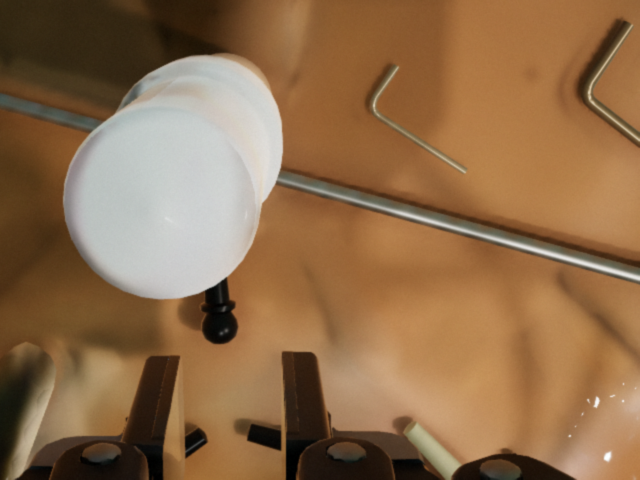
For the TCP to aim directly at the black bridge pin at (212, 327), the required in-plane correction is 0.005 metres left and 0.006 metres up.
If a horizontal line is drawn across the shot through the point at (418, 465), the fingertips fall above it.
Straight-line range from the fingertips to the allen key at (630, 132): 0.093 metres.
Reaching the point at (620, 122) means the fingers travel 0.075 metres right, 0.046 metres up and 0.028 metres forward.
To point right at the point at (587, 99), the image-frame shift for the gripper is up.
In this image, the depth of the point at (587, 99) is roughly 0.178 metres.
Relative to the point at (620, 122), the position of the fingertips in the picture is lower.
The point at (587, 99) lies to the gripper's right.
